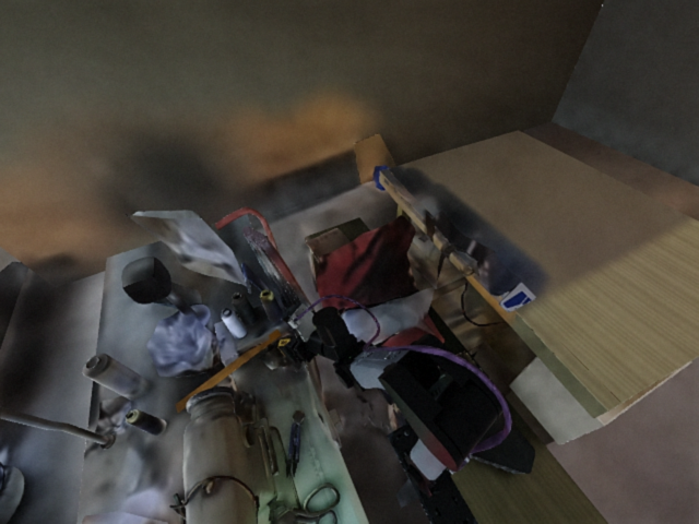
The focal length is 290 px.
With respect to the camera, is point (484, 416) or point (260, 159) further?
point (260, 159)

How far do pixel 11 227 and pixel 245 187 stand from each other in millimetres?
1276

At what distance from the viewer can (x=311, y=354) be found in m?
0.691

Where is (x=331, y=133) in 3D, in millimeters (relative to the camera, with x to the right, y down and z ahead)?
(-129, -917, 2104)

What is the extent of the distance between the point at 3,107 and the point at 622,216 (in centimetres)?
259.3

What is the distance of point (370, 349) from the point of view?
0.486 metres

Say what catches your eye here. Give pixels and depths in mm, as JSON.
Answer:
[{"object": "dark thread spool", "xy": [277, 314], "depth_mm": 840}, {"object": "large grey-beige cylinder", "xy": [228, 489], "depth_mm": 458}, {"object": "black rounded block", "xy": [153, 274], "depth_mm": 734}, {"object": "crumpled plastic film", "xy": [189, 354], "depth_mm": 789}]

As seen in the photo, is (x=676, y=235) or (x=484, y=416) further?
(x=676, y=235)

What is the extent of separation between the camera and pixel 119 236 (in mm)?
1930

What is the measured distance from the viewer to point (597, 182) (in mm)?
1166

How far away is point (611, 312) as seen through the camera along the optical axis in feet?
2.576

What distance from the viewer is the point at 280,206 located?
7.610 feet

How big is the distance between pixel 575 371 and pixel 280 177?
199.6cm

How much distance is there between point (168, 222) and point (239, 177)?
1.207m

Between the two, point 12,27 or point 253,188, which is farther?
point 253,188

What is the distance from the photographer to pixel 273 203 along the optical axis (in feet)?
7.461

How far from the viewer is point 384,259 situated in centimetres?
125.3

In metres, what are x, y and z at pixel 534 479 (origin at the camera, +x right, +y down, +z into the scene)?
(0.553, 0.651, 0.879)
